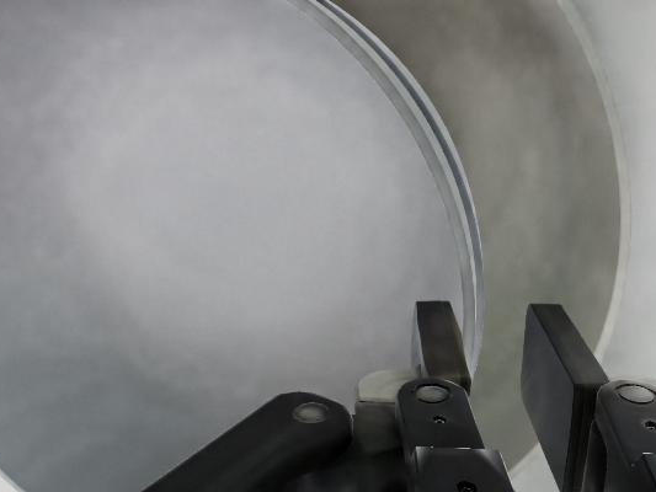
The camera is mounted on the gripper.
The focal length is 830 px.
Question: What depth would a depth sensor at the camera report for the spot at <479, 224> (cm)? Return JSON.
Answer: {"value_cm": 26.1}

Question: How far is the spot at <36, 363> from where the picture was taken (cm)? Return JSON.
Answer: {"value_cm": 27.3}

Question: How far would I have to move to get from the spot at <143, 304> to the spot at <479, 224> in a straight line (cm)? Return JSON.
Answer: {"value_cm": 11.9}

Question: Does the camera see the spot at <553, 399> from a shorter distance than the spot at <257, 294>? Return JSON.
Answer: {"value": true}

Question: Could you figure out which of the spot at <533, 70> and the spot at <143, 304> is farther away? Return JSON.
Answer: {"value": "spot at <143, 304>"}

